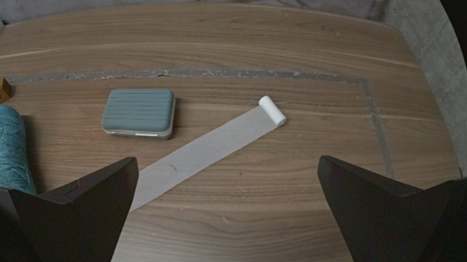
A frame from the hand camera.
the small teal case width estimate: 8.2 centimetres
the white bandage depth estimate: 37.4 centimetres
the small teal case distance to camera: 38.1 centimetres
